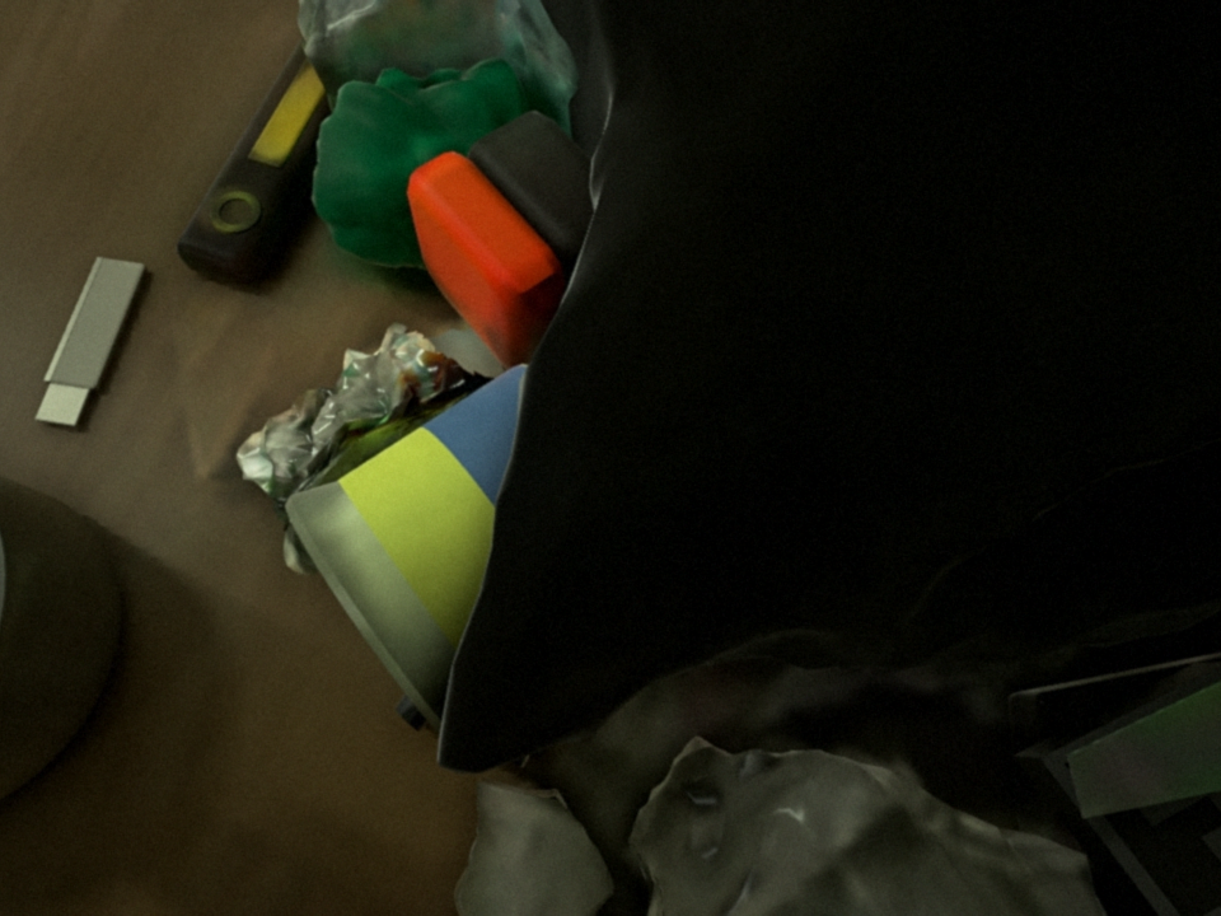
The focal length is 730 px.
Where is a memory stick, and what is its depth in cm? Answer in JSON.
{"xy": [87, 359], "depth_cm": 21.7}
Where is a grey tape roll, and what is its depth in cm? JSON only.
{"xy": [26, 537], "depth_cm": 16.5}
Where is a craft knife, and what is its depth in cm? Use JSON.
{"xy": [252, 171], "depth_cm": 23.2}
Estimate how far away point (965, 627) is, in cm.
17.1
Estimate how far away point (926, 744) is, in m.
0.196
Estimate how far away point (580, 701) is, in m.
0.136
